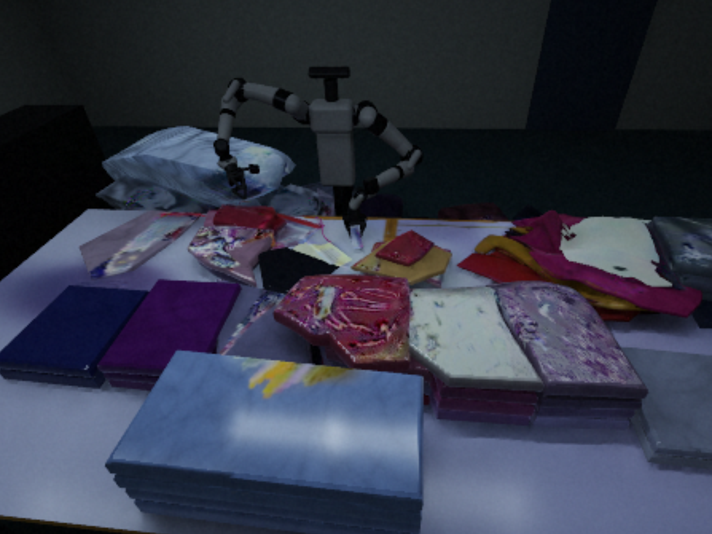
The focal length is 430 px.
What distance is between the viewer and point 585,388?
107.0cm

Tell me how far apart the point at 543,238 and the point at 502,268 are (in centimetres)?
25.0

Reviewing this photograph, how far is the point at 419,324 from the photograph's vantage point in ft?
4.138

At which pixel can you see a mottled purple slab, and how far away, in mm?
(566,365), 1113 mm

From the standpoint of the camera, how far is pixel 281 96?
1826 millimetres

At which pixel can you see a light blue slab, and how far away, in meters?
(277, 451), 0.916 meters

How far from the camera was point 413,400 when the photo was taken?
0.998m

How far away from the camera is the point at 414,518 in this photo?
0.869 metres

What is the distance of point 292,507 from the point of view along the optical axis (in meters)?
0.914

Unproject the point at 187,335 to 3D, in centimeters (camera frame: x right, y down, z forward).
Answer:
(-52.1, 21.1, 133.6)

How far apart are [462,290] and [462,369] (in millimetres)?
333

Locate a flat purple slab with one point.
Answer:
(160, 324)

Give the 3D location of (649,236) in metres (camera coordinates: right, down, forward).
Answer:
(1.167, -0.120, 1.685)

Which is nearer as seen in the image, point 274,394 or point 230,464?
point 230,464

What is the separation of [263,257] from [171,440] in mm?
935

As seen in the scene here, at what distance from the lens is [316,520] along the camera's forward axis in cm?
94.9

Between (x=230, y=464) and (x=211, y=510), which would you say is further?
(x=211, y=510)

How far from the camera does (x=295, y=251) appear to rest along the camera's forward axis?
73.08 inches

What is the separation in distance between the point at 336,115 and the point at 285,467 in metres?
1.473

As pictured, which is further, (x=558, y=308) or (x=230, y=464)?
(x=558, y=308)
